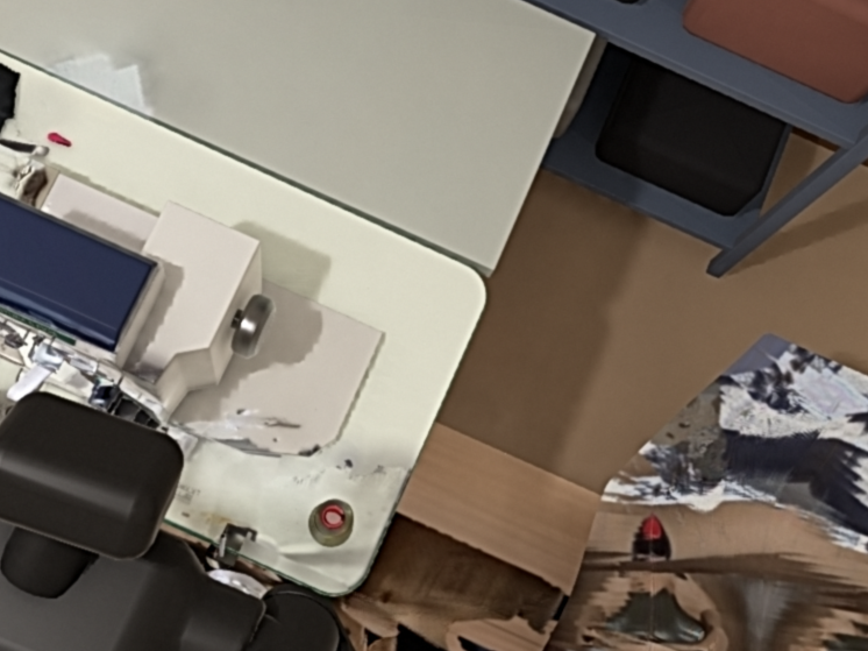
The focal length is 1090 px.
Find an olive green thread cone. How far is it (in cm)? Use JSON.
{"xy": [320, 532], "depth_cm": 149.5}
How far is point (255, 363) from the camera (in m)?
1.618
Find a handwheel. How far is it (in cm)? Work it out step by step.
Position in the image: (248, 327)
Opposite edges: (237, 353), (263, 295)
Size in pixels = sqrt((263 - 237)**2 + (353 - 295)**2) = 64 px
Physical size ~ 8.6 cm
Distance from the camera = focal length * physical size / size in pixels = 1090 * 8.6 / 64 = 146.5 cm
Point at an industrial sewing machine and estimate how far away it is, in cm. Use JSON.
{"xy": [115, 278], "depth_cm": 131.7}
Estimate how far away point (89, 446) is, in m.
0.866
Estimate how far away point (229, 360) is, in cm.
161.5
